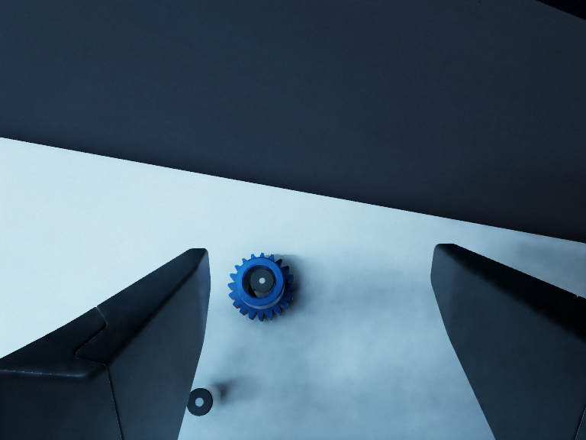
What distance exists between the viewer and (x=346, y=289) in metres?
0.163

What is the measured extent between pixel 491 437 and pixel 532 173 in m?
0.100

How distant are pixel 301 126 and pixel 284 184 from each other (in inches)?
1.02

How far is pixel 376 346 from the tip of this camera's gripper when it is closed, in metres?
0.061

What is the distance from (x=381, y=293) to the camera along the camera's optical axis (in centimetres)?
16.2

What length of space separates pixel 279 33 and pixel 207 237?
0.315 ft

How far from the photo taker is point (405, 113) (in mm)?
190

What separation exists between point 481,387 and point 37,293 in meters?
0.145

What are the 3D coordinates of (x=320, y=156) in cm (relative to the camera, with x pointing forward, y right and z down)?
(18.4, 1.1, -2.5)

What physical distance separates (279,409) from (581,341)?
109mm

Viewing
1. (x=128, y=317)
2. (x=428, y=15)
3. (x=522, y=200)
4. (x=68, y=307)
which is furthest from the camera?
(x=428, y=15)

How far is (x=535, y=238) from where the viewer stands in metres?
0.169

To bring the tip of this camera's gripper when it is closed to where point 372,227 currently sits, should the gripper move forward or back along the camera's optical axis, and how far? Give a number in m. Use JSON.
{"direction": "forward", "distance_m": 0.059}

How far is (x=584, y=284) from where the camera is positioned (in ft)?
0.540

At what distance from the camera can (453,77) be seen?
0.641 feet

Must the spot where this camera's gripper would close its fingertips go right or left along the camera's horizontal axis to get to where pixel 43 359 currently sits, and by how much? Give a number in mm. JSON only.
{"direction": "left", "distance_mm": 38}

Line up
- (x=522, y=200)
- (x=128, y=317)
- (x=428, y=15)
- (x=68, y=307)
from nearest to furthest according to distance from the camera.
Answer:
(x=128, y=317)
(x=68, y=307)
(x=522, y=200)
(x=428, y=15)

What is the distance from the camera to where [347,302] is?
0.161m

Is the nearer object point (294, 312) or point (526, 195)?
point (294, 312)

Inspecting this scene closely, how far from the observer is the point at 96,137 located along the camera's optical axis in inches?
7.27

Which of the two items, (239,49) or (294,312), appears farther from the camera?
(239,49)

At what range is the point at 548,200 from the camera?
18.1 cm

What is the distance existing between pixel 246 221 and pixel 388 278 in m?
0.055

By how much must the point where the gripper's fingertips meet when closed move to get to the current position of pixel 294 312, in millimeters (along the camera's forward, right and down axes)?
(50, -6, 21)

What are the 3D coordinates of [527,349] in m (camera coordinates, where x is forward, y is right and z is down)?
(0.074, 0.038, 0.021)

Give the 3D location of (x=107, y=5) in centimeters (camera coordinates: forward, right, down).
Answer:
(20.2, -8.2, -9.4)
